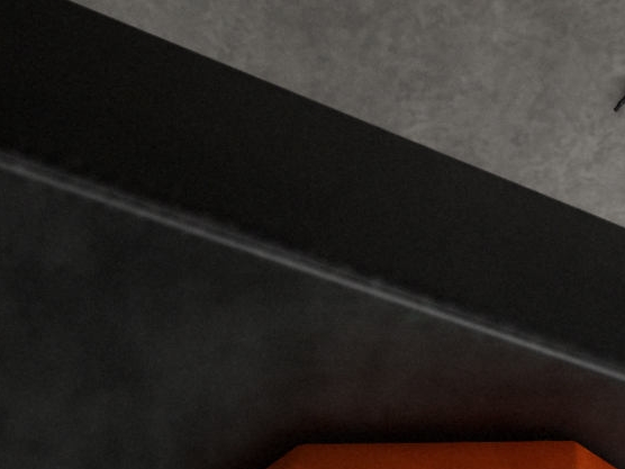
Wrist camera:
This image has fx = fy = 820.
(1) Estimate the true distance between the point at (323, 396) and the point at (172, 270).
Solution: ~1.8 cm
(2) In this picture, how far from the camera is the point at (325, 147)?
Solution: ~7.9 cm
(3) Find the depth of the point at (175, 364).
Solution: ~7.6 cm
